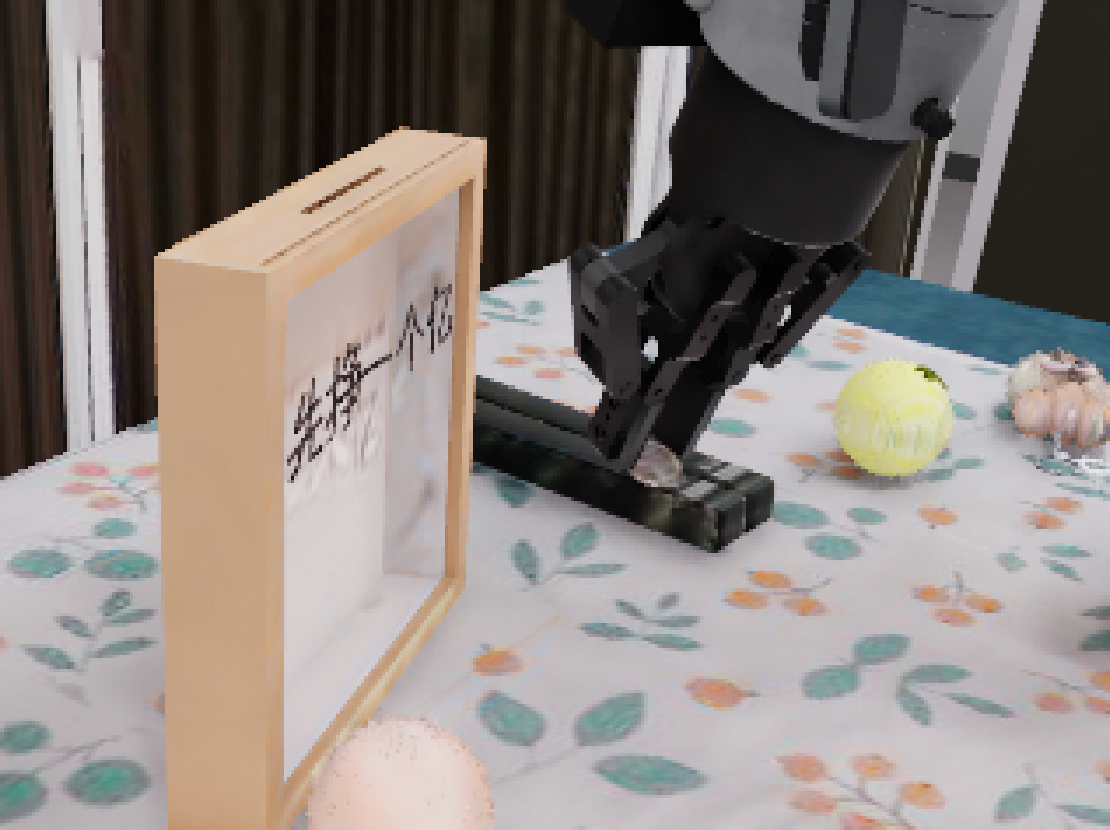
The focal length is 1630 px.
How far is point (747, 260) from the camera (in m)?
0.569
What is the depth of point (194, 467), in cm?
54.4
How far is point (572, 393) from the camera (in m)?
1.046
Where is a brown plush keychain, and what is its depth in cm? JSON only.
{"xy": [1045, 397], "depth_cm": 101.7}
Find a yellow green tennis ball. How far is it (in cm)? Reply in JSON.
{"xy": [877, 418], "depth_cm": 93.3}
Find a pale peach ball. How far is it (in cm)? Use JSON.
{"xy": [407, 786], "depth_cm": 55.2}
